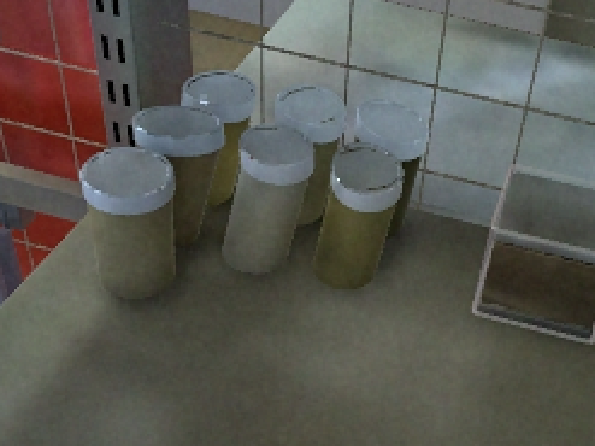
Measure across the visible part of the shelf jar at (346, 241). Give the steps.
Actual span ≈ 4.1 cm
Opposite edges: (320, 233), (382, 252)
Apparent span = √((382 − 320)² + (252 − 233)²) = 65 px
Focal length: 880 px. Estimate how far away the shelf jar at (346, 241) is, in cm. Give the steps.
Distance from the camera = focal length × actual span / apparent span = 880 × 4.1 / 65 = 55.5 cm
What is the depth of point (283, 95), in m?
0.596
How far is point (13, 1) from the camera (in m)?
0.655
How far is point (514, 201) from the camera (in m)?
0.547
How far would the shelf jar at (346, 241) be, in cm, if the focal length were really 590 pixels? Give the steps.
Distance from the camera = focal length × actual span / apparent span = 590 × 4.1 / 65 = 37.2 cm
